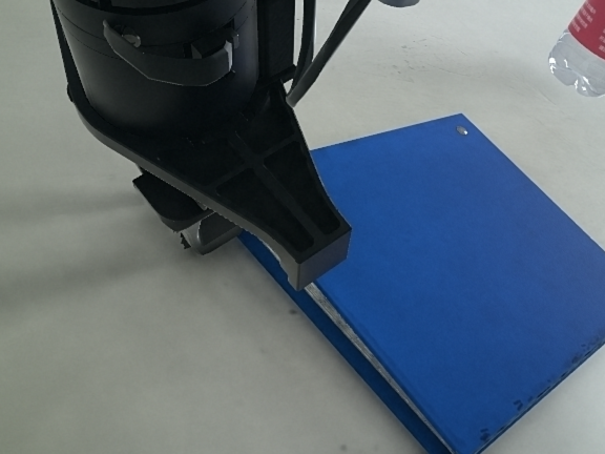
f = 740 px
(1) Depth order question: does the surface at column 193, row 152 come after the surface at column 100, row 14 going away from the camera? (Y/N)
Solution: Y
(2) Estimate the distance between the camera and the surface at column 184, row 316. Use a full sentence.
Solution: The surface at column 184, row 316 has a depth from the camera of 27.9 cm.
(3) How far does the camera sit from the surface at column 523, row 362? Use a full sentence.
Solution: Looking through the camera, the surface at column 523, row 362 is about 31.0 cm away.
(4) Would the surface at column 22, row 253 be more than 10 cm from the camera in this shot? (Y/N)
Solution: Y
